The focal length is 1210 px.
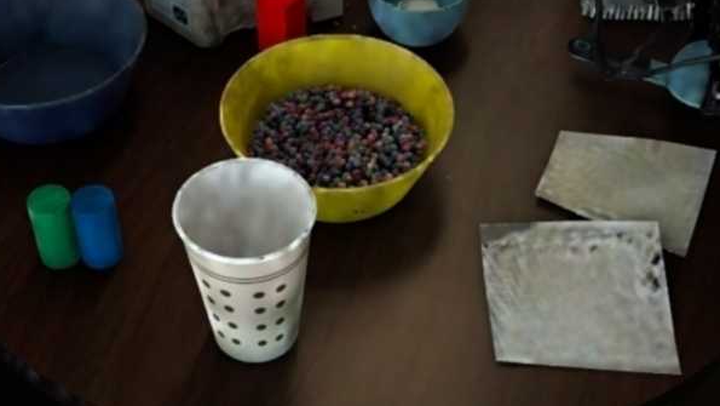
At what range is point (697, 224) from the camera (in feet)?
3.007

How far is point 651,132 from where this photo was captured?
987 mm

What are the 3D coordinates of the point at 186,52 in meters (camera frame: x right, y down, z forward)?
(-0.150, -0.130, 1.049)

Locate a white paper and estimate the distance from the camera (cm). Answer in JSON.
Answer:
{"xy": [668, 176], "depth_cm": 95.0}

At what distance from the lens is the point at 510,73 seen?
1036 mm

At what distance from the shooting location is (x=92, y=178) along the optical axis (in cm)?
94.0

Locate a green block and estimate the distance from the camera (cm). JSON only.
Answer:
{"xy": [63, 251], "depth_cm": 86.2}

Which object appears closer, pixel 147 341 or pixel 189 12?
pixel 147 341

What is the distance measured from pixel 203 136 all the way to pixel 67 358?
23.4 centimetres

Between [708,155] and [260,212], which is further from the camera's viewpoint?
[708,155]

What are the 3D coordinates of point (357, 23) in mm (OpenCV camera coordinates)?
(-2, -160, 1081)

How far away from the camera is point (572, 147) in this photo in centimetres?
97.1

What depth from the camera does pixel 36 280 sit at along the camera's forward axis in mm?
868

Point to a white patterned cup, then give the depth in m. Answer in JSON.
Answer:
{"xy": [231, 210], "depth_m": 0.805}

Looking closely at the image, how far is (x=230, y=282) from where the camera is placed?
74.4 centimetres

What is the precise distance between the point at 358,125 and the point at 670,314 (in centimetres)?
27.3

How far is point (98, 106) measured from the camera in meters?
0.947

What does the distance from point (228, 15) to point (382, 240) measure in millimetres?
275

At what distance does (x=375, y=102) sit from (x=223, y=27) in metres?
0.174

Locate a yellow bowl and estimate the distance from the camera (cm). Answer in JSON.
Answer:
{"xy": [322, 53], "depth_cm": 96.7}
